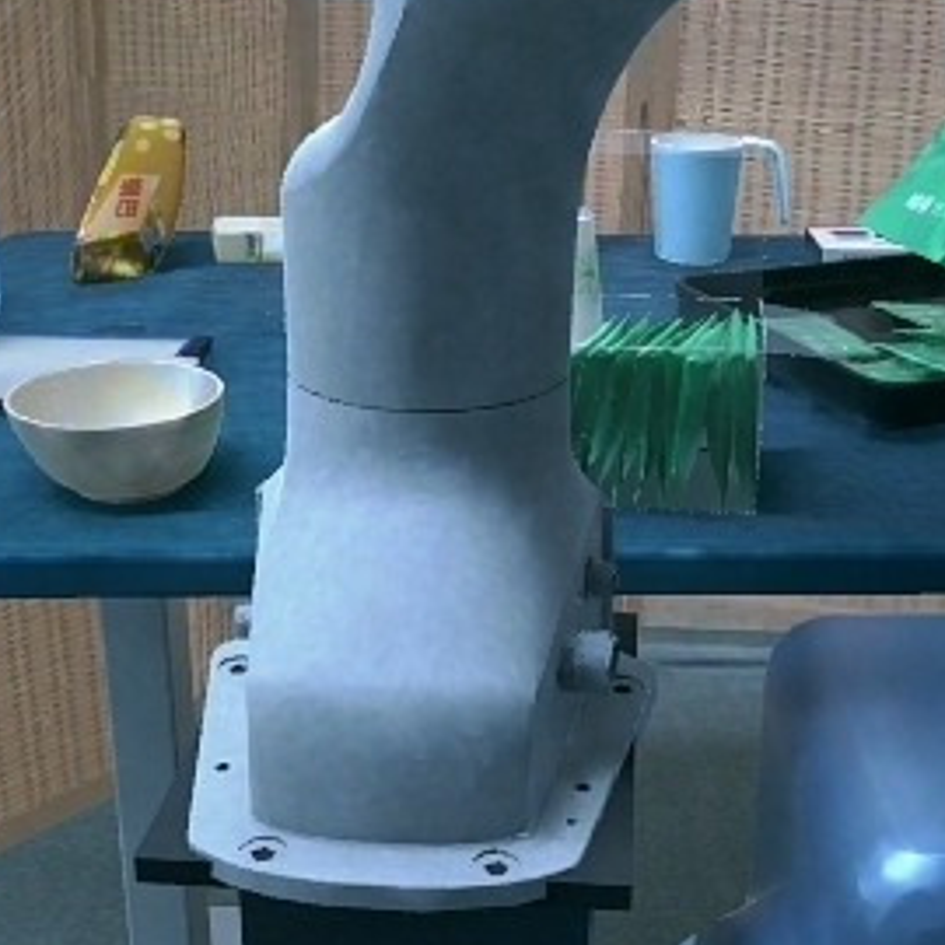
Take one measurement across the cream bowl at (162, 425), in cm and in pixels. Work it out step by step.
True size ≈ 10.7 cm
Opposite edges: (14, 432), (220, 432)
Size in the image = 220 - 14 = 206 px
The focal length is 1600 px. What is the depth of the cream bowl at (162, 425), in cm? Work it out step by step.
Distance from the camera = focal length * true size / size in the image = 1600 * 10.7 / 206 = 83.1 cm
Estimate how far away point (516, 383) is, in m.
0.580
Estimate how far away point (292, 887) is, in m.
0.533
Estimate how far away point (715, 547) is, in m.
0.813
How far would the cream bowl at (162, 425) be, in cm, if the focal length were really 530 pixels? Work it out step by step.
Distance from the camera = focal length * true size / size in the image = 530 * 10.7 / 206 = 27.5 cm
